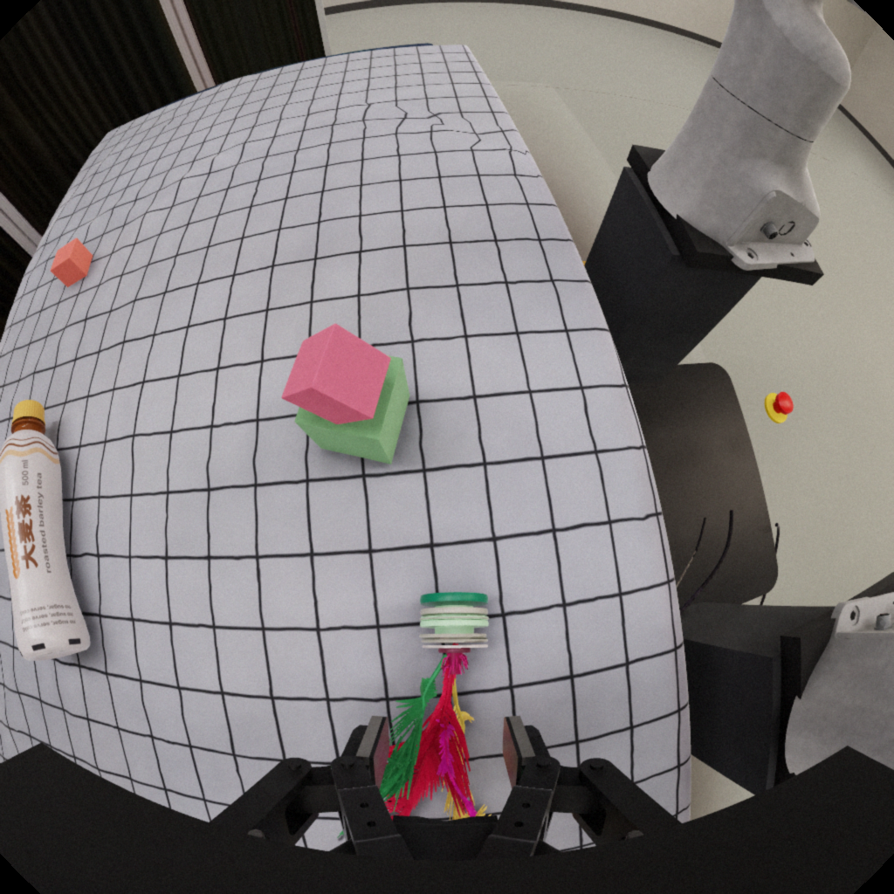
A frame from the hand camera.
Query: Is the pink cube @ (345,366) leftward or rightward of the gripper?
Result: Left.
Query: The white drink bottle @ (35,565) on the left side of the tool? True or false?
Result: True.
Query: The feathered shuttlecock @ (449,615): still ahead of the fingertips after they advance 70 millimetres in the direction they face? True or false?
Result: False.
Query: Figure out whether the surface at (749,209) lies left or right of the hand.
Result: Right.
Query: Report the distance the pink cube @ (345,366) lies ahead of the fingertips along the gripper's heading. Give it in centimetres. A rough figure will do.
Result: 1 centimetre.
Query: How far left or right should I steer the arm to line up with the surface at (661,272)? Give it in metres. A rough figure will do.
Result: Right 0.21 metres.
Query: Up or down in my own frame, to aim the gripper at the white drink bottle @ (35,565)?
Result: Move the gripper up.
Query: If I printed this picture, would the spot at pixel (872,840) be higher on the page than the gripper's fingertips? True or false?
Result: False.
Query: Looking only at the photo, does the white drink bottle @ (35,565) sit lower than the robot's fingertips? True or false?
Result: False.
